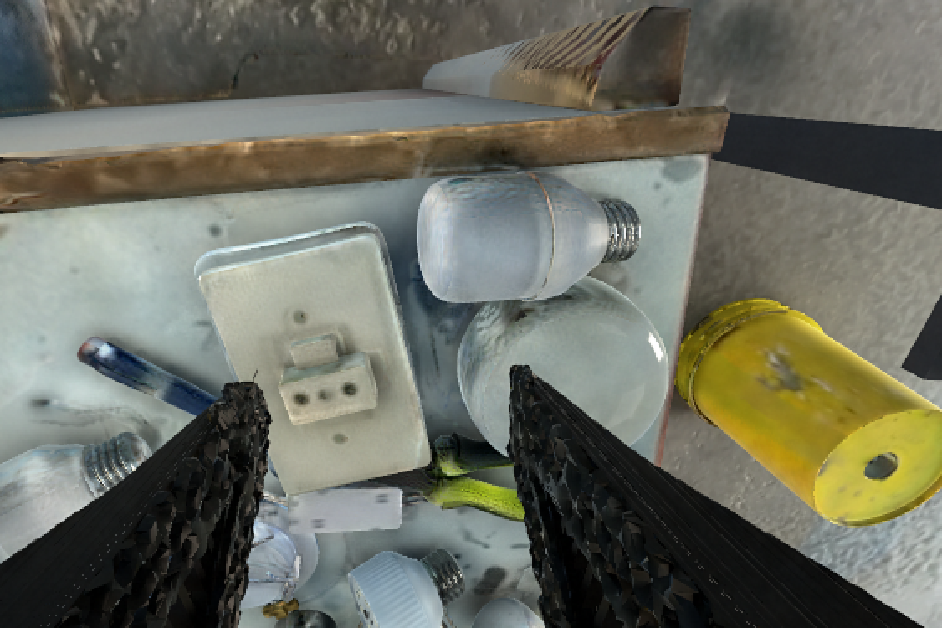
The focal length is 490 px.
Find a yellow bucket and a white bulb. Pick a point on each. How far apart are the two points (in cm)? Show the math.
Yellow bucket: pixel (787, 372), depth ≈ 90.5 cm
White bulb: pixel (471, 258), depth ≈ 16.4 cm
Offset across the image ≈ 70.6 cm
Depth offset = 90.5 − 16.4 = 74.1 cm
Total distance = √(offset across the image² + depth offset²) = √(70.6² + 74.1²) = 102.3 cm
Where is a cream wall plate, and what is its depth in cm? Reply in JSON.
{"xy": [353, 406], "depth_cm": 19.1}
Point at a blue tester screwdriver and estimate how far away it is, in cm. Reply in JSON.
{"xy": [153, 377], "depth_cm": 21.4}
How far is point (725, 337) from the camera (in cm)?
103.7
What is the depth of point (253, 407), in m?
0.090
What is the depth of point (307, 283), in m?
0.182
